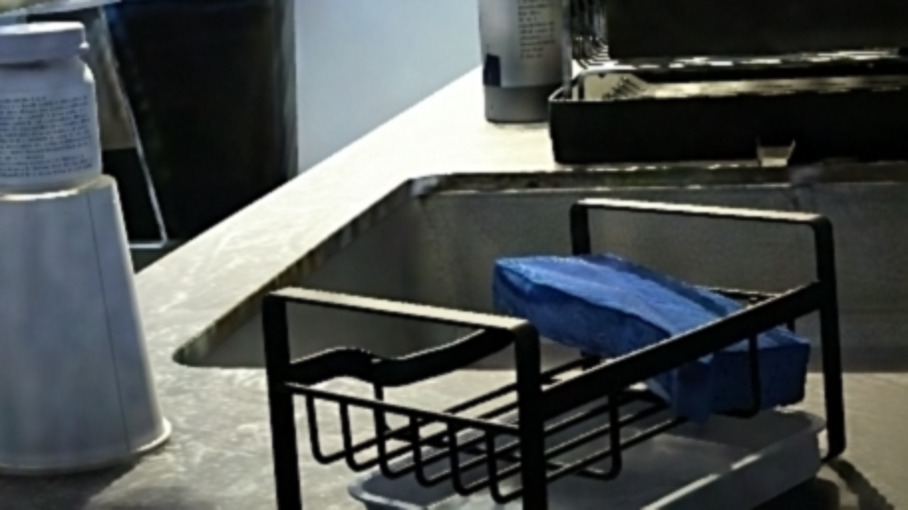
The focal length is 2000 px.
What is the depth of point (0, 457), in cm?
80.2
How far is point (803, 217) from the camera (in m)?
0.728
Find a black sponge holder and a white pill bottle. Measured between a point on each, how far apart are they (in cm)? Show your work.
Black sponge holder: at (571, 395), depth ≈ 61.9 cm
White pill bottle: at (48, 145), depth ≈ 79.6 cm
Difference in the image plane ≈ 19.6 cm
Depth difference = 79.6 - 61.9 = 17.7 cm
Straight-line distance = √(difference in the image plane² + depth difference²) = √(19.6² + 17.7²) = 26.4 cm
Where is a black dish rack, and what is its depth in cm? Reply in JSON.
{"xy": [779, 110], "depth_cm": 137.1}
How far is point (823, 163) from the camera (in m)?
1.353
